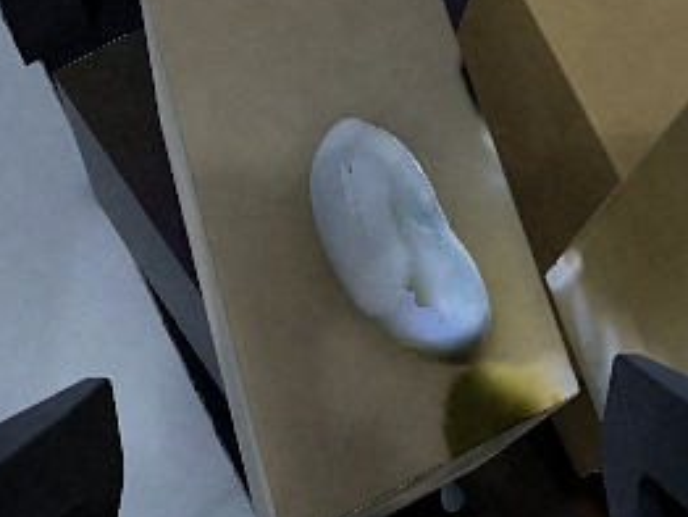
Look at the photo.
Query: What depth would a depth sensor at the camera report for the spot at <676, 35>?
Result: ~0.25 metres
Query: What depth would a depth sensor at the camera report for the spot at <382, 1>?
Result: ~0.25 metres
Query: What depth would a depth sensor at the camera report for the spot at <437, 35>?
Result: ~0.25 metres
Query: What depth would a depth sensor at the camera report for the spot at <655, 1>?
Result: ~0.25 metres
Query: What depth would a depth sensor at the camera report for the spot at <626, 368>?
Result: ~0.10 metres
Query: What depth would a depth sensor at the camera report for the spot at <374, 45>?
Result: ~0.24 metres
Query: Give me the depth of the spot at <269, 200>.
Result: ~0.23 metres
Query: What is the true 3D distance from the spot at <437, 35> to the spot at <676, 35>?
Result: ~0.06 metres
